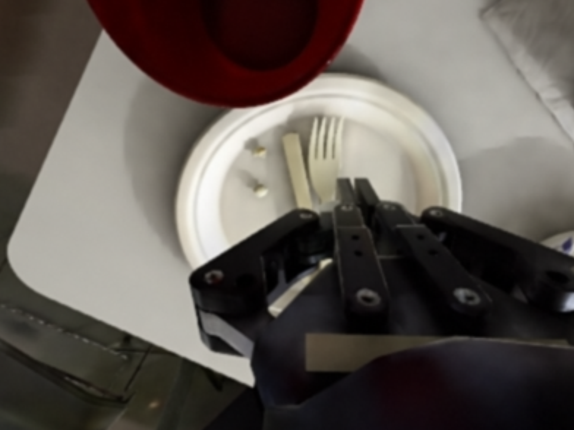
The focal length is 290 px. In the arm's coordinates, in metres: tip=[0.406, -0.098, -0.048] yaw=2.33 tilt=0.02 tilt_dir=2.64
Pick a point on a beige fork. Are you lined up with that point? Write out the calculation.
Beige fork: pixel (322, 168)
Spot straight below the gripper: (338, 165)
Error right in the image ≈ -0.011 m
Error up in the image ≈ -0.002 m
Image right, in the arm's axes = (cos(yaw), sin(yaw)) = (cos(2.33), sin(2.33)) = (-0.688, 0.725)
Image up, in the arm's axes = (-sin(yaw), cos(yaw)) = (-0.725, -0.688)
Move = error right × image right + error up × image up = -0.011 × (-0.688, 0.725) + (-0.002) × (-0.725, -0.688) = (0.009, -0.007) m
Goal = tip + move = (0.406, -0.098) + (0.009, -0.007) = (0.415, -0.105) m
Distance to move = √(0.009² + (-0.007)²) = 0.011 m
Lined up (within 0.02 m)? 0.011 < 0.02, so yes
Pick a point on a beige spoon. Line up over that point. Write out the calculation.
Beige spoon: pixel (292, 141)
Spot straight below the gripper: (338, 165)
Error right in the image ≈ -0.034 m
Error up in the image ≈ 0.019 m
Image right, in the arm's axes = (cos(yaw), sin(yaw)) = (cos(2.33), sin(2.33)) = (-0.688, 0.725)
Image up, in the arm's axes = (-sin(yaw), cos(yaw)) = (-0.725, -0.688)
Move = error right × image right + error up × image up = -0.034 × (-0.688, 0.725) + 0.019 × (-0.725, -0.688) = (0.010, -0.038) m
Goal = tip + move = (0.406, -0.098) + (0.010, -0.038) = (0.416, -0.136) m
Distance to move = √(0.010² + (-0.038)²) = 0.039 m
Lined up already (within 0.02 m)? 0.039 ≥ 0.02, so no
